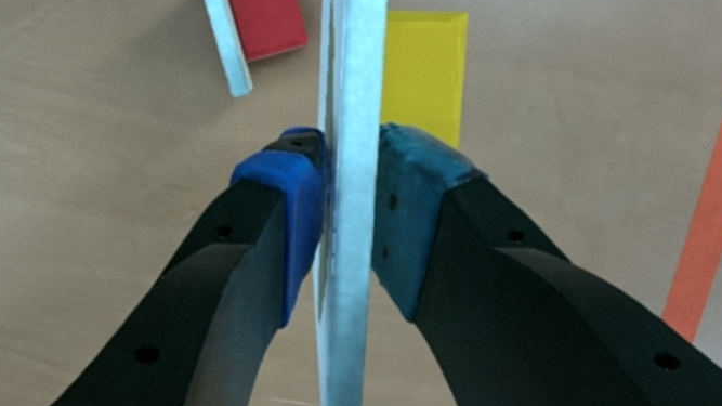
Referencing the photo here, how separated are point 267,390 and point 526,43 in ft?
0.730

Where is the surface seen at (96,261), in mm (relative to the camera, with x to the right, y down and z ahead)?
(-138, 31, 338)

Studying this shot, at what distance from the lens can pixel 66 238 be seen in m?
0.334

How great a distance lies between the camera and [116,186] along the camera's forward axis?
0.332 metres

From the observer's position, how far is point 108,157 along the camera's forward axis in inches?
12.94

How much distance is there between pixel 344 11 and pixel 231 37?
132 mm

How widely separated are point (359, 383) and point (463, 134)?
0.250m

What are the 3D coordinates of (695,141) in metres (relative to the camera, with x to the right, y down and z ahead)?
(0.165, -0.031, 0.353)

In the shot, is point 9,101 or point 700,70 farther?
point 700,70

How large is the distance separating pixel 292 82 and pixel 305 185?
0.795ft

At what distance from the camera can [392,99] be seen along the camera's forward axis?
173 mm

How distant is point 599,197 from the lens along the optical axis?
0.354m

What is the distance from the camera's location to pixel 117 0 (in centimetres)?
31.5

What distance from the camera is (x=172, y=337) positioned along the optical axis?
59 millimetres

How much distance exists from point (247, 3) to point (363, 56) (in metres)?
0.224

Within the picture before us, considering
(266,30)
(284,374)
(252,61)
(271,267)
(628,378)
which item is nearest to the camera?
(628,378)

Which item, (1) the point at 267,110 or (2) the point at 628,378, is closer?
(2) the point at 628,378

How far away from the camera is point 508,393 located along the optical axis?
3.31 inches

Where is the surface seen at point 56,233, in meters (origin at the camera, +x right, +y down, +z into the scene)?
(-0.158, 0.016, 0.333)

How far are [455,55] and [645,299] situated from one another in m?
0.246

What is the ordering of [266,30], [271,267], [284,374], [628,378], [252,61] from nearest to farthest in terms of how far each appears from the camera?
[628,378]
[271,267]
[266,30]
[252,61]
[284,374]

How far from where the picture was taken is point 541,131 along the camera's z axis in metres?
0.346

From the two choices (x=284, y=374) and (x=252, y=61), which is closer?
(x=252, y=61)
